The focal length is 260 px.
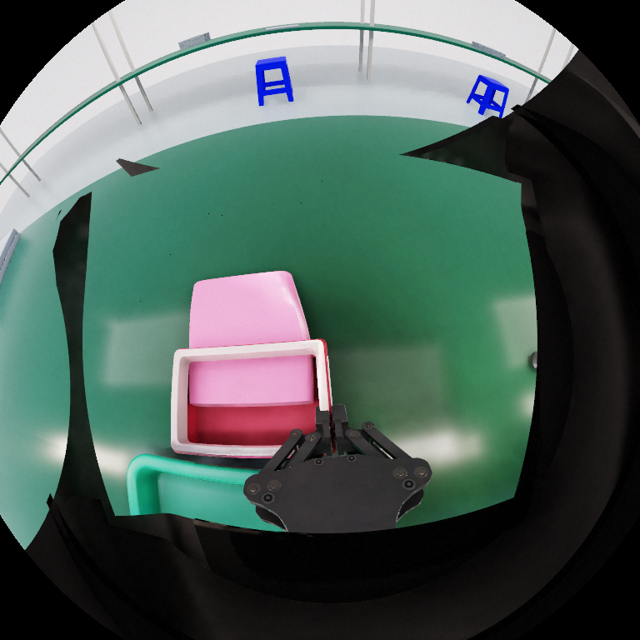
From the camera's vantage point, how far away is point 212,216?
0.292 metres

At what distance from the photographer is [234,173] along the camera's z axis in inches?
12.69

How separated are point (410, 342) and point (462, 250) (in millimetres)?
135

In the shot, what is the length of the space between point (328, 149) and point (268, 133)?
0.125 m

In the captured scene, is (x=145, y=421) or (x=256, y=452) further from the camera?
(x=145, y=421)

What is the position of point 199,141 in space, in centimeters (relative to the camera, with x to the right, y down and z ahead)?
(-23.1, -34.4, 37.6)

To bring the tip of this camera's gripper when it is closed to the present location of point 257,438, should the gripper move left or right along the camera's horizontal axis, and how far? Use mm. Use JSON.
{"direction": "left", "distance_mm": 58}

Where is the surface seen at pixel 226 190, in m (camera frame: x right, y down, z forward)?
(-0.129, -0.178, 0.309)

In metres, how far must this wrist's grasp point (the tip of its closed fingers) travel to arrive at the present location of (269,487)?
0.079

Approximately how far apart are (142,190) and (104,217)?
88mm

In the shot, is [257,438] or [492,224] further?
[492,224]

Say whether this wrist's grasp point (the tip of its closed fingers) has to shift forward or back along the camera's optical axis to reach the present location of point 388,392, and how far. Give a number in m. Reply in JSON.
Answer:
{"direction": "forward", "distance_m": 0.038}

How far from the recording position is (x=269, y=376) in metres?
0.184

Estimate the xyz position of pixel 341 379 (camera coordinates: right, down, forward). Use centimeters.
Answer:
(1.8, 5.1, 21.6)

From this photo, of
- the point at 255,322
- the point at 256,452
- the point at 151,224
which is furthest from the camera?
the point at 151,224

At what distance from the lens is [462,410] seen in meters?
0.200

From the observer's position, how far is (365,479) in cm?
10.3

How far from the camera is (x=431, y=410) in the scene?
20.3 cm

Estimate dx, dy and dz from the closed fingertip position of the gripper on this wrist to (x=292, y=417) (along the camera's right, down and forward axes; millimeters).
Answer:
(-29, 18, 24)

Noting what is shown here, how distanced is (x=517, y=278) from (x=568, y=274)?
12.90 inches

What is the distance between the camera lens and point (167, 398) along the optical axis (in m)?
0.213

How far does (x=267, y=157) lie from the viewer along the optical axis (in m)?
0.333

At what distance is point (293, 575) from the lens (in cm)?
1.4

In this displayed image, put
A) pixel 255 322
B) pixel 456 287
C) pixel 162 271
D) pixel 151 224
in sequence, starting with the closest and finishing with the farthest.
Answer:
pixel 255 322 < pixel 456 287 < pixel 162 271 < pixel 151 224

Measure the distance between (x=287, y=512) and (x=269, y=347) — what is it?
0.108m

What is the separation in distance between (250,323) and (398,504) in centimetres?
16.8

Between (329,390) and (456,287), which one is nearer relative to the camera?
(329,390)
